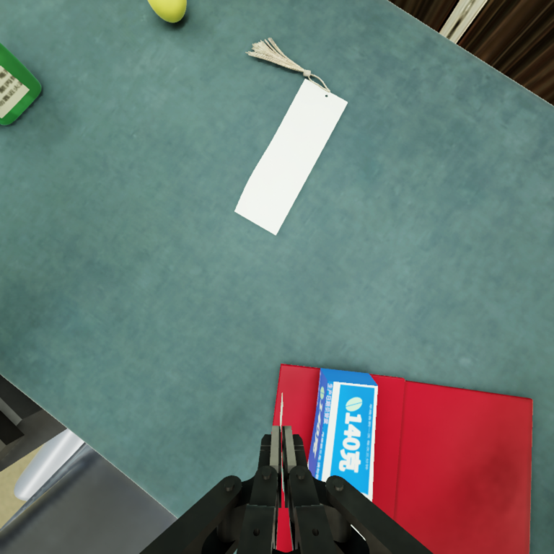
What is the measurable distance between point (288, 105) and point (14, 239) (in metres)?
0.397

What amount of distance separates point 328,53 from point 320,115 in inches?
3.75

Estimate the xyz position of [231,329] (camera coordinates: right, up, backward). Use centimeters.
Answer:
(-5.7, -6.5, -24.8)

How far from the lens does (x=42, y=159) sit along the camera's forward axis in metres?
0.264

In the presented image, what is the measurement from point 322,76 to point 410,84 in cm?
12.2

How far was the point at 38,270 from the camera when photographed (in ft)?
0.828

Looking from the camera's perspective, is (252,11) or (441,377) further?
(252,11)

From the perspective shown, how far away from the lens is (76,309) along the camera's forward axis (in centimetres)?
24.9

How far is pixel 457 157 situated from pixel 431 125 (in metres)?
0.056

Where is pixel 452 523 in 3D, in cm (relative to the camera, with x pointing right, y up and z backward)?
(19.9, -27.9, -22.7)

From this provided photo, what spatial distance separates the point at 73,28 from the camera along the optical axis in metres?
0.280

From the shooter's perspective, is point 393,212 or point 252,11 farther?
point 252,11

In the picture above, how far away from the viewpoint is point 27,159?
0.867 ft

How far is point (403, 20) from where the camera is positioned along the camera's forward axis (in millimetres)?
284

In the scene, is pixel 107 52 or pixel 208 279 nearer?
pixel 208 279

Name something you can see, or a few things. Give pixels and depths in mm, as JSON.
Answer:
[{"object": "white bookmark", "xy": [301, 155], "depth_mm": 265}]

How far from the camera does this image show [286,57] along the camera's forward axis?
0.272m

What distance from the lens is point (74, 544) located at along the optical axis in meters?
0.262
